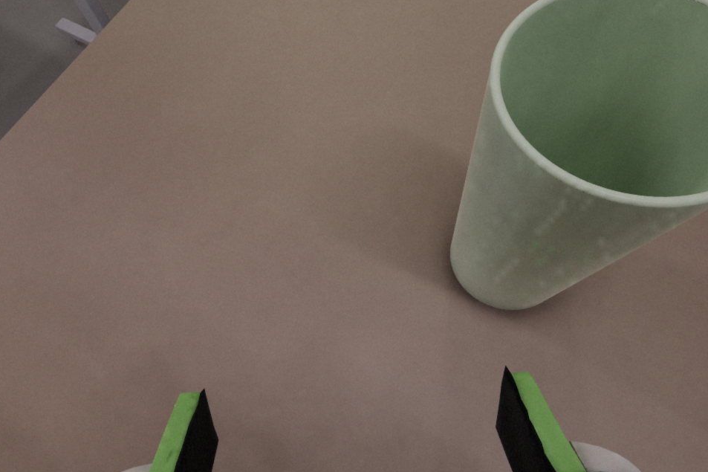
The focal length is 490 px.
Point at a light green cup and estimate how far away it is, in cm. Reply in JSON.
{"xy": [569, 177], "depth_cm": 14.4}
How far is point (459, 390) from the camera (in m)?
0.275
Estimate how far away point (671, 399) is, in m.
0.261
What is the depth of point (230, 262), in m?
0.321
